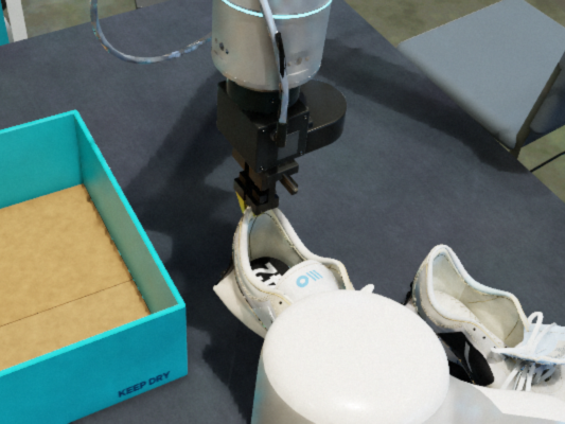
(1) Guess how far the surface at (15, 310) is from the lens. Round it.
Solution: 110 centimetres
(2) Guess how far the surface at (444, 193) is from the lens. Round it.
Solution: 130 centimetres
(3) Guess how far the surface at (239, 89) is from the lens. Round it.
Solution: 75 centimetres
